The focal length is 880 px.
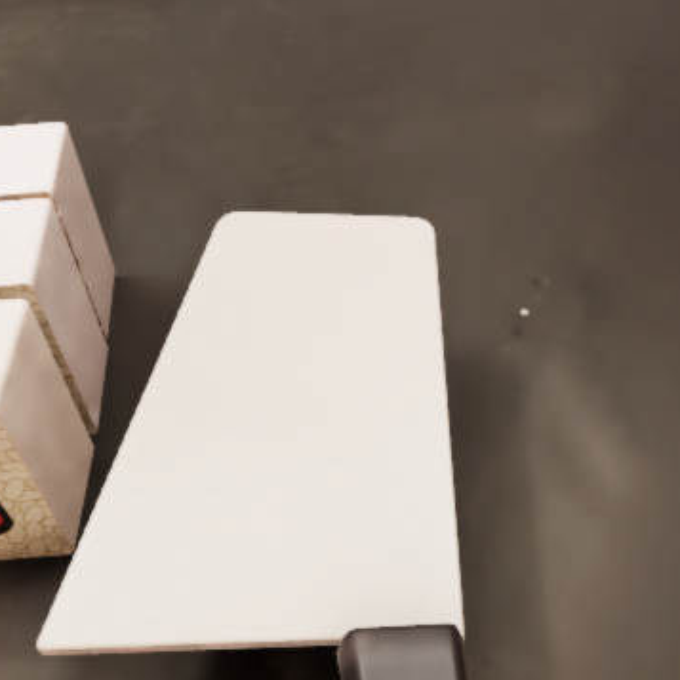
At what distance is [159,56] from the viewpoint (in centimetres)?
25.3

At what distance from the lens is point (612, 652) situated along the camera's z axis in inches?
5.00

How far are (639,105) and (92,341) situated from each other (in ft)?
0.494

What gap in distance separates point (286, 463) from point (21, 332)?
0.042 meters

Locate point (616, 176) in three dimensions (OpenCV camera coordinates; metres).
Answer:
(0.066, -0.039, 0.205)

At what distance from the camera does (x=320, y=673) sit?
12.9cm

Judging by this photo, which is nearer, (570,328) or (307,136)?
(570,328)

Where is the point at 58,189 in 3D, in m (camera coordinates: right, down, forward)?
(-0.047, -0.025, 0.153)

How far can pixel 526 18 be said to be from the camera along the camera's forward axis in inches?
10.20

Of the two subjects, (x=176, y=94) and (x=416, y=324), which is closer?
(x=416, y=324)

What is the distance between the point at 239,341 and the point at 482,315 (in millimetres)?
59

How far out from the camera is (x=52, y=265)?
0.145m

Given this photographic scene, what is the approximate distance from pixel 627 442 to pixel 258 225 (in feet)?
0.248

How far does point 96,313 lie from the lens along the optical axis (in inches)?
6.70

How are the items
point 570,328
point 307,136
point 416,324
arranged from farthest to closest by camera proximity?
point 307,136 > point 570,328 > point 416,324

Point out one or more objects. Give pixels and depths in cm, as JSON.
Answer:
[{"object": "cleaver", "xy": [240, 496], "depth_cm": 12.0}]

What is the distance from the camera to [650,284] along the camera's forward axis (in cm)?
17.9

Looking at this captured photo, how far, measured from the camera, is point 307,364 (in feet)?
0.441
